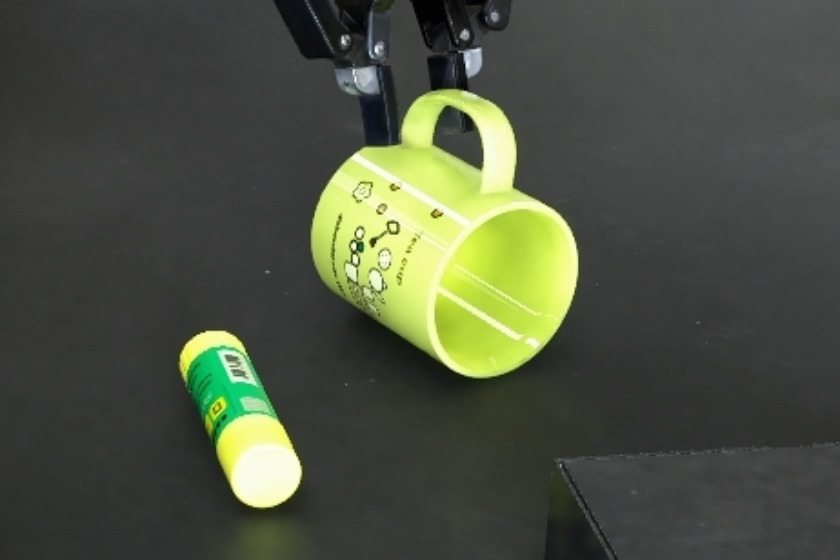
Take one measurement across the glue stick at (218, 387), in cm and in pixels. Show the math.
Actual size ≈ 2.9 cm
Endpoints: (192, 399), (254, 371)
Apparent size = sqrt((254 - 192)^2 + (399 - 371)^2) = 68 px
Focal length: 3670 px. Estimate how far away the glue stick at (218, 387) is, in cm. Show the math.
Depth = focal length * actual size / apparent size = 3670 * 2.9 / 68 = 156.5 cm
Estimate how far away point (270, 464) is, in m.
1.542
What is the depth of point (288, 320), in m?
1.718
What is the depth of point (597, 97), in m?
2.003
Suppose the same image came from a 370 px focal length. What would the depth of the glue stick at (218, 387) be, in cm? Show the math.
Depth = focal length * actual size / apparent size = 370 * 2.9 / 68 = 15.8 cm
